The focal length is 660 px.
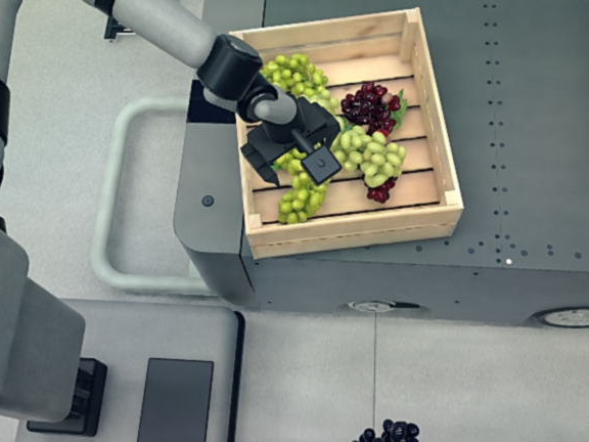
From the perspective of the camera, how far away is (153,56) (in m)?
2.054

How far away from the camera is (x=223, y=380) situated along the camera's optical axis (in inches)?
58.47

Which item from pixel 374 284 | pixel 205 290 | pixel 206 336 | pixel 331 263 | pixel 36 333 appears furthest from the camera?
pixel 205 290

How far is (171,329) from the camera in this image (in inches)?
60.01

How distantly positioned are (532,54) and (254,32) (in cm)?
59.9

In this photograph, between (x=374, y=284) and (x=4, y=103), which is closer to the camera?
(x=4, y=103)

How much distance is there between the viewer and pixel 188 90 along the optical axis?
6.566ft

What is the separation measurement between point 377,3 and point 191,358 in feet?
2.967

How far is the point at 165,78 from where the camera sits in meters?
2.022

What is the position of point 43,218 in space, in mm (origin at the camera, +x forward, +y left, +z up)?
(1867, 710, 7)

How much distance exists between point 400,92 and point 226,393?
755 mm

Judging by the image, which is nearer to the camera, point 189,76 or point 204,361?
point 204,361

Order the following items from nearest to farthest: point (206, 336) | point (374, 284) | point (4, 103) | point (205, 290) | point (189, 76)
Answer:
point (4, 103)
point (374, 284)
point (206, 336)
point (205, 290)
point (189, 76)

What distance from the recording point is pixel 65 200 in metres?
1.885

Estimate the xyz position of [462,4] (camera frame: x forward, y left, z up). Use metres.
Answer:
(1.489, -0.375, 0.482)

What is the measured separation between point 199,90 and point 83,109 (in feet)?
2.315

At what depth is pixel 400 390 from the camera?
1.643 m

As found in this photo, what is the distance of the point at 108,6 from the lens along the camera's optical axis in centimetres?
77.0

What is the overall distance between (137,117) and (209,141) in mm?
667

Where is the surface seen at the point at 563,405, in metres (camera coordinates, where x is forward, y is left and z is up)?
(1.611, -0.648, -0.444)

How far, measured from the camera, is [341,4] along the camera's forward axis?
1.506 m

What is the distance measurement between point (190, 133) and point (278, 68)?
0.234m

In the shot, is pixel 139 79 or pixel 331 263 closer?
pixel 331 263
